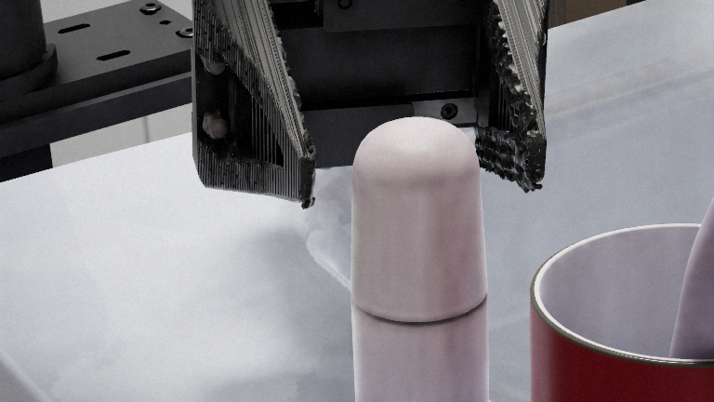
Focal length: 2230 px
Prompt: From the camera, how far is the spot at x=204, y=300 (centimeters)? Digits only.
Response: 79.6

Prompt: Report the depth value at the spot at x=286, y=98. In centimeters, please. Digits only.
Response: 64.2

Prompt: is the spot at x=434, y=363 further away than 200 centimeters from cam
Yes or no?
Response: no

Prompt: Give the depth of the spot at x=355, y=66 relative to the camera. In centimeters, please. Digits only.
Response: 70.7

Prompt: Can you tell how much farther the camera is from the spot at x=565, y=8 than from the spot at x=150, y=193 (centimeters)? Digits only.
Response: 142.2

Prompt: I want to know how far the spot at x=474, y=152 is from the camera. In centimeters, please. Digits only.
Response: 62.5

